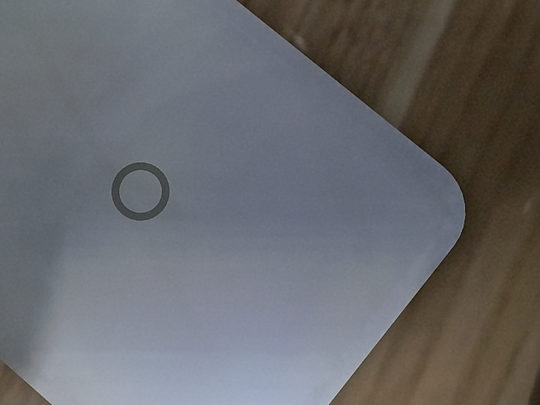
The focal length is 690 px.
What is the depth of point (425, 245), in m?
0.122
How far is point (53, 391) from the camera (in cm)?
12.0
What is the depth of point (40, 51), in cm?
12.6
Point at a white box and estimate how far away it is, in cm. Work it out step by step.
Position in the image: (63, 105)
Opposite edges: (6, 365), (275, 31)
Size in pixels = √((275 − 6)² + (365 − 31)²) = 429 px
Physical size ≈ 7.6 cm
Distance from the camera = focal length × physical size ÷ size in pixels = 690 × 7.6 ÷ 429 = 12.2 cm
